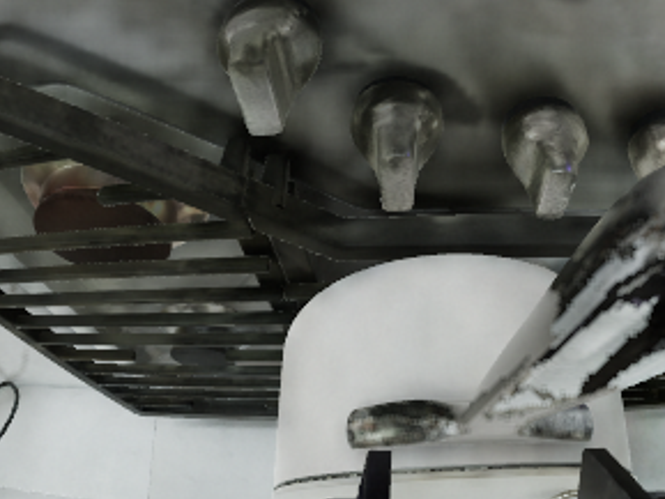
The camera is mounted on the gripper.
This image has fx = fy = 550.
From where this photo was taken, how far away is the white saucepan at (553, 352)? Use a full sentence. -> The z-distance from the camera to the white saucepan at (553, 352) is 2.6 inches.
How far from the white saucepan at (553, 352) is the hob knob at (548, 178)? Use a full sentence. -> The distance separating the hob knob at (548, 178) and the white saucepan at (553, 352) is roughly 6.5 inches.
What's the distance from my viewpoint to the hob knob at (548, 178)? Use a full sentence. -> The estimated depth of the hob knob at (548, 178) from the camera is 8.4 inches.
